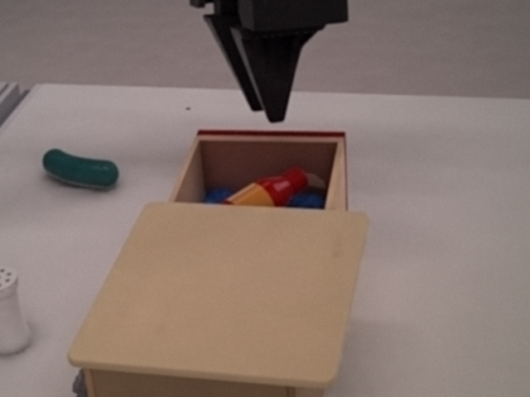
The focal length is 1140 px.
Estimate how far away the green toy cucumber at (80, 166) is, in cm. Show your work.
Physical span ~ 2.3 cm
Opposite edges: (77, 184), (83, 157)
Apparent span = sqrt((83 - 77)**2 + (184 - 157)**2) = 28 px
Distance = focal length * physical span / apparent span = 1140 * 2.3 / 28 = 93.6 cm
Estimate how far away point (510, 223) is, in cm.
87.1
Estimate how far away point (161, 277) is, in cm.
67.0
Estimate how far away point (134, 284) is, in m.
0.666
